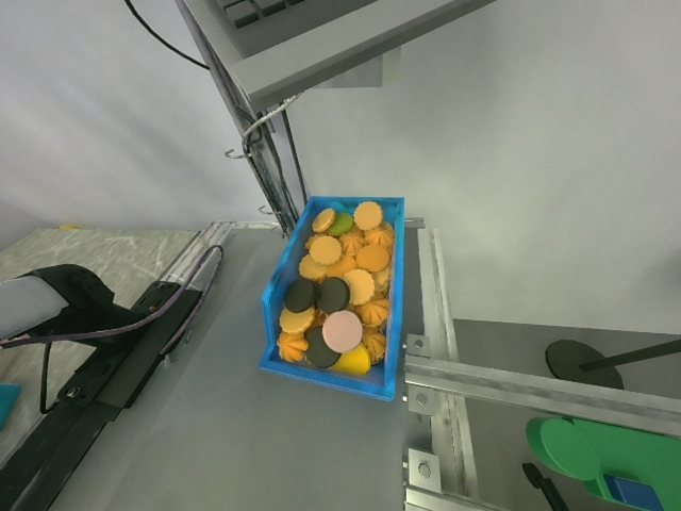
Please identify which of the pink toy cookie at <347, 336> and the biscuit toy cookie at <324, 219> is nearest the camera. -> The pink toy cookie.
What is the distance between the camera and the swirl toy cookie at <350, 246> in cm? Roughly is fine. -> 28 cm.
Camera-to-surface at <69, 432> range in cm? Roughly is fine. -> 27 cm.
Give an estimate of the distance between the dark toy cookie at <331, 289> and the surface at <114, 17>. (Unit: cm) Roughly is fine. -> 45 cm.
How far away does the surface at <233, 227> sit from the point where this was shot in cm? Roughly is fine. -> 51 cm.
